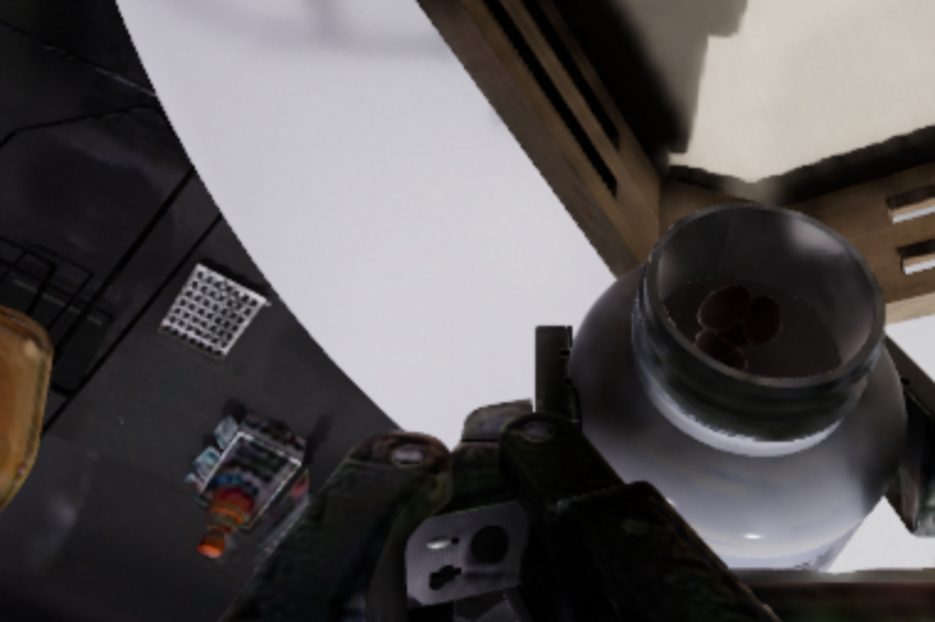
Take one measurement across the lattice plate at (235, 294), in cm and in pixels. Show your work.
Physical size ~ 18.1 cm
Edges: (177, 294), (241, 332)
Size in the image = sqrt((241 - 177)**2 + (332 - 294)**2) = 74 px
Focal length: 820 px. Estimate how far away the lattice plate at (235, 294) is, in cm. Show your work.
Depth = focal length * physical size / size in the image = 820 * 18.1 / 74 = 200.6 cm
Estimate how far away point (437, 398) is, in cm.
37.5
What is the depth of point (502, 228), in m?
0.294
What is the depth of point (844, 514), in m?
0.121
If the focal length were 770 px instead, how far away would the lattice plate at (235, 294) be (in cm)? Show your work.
Depth = focal length * physical size / size in the image = 770 * 18.1 / 74 = 188.3 cm
